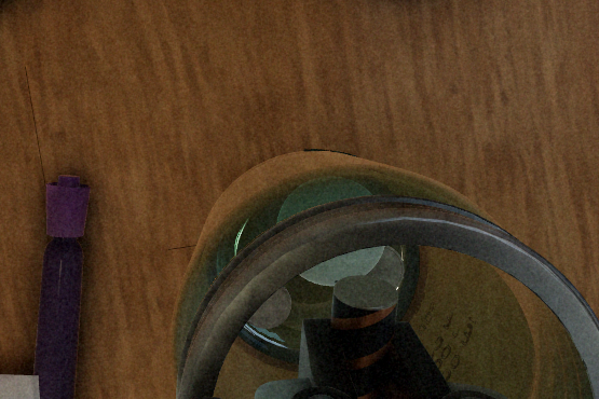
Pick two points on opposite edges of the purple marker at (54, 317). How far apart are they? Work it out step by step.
True size ~ 1.7 cm
Endpoints: (37, 316), (79, 319)
Apparent size = sqrt((79 - 37)**2 + (319 - 316)**2) = 42 px
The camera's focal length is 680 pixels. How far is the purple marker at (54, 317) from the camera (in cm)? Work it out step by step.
Distance = focal length * true size / apparent size = 680 * 1.7 / 42 = 27.5 cm
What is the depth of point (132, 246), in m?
0.298
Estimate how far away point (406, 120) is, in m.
0.293
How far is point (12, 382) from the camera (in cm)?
28.4
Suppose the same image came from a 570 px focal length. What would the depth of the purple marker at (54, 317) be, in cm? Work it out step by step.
Distance = focal length * true size / apparent size = 570 * 1.7 / 42 = 23.1 cm
